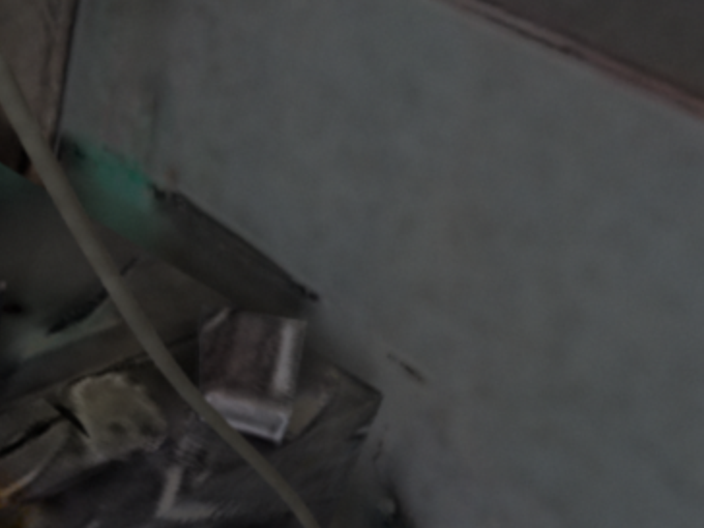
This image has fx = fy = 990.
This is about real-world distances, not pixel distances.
Length of the straight line joining pixel [265, 432] and pixel [194, 403]? No need to be exact.
0.09 meters
Given pixel [93, 296] and pixel [72, 453], return the one farther from the camera.
Pixel [93, 296]
Distance from camera: which is greater, pixel [254, 492] or pixel [304, 515]?
Pixel [254, 492]
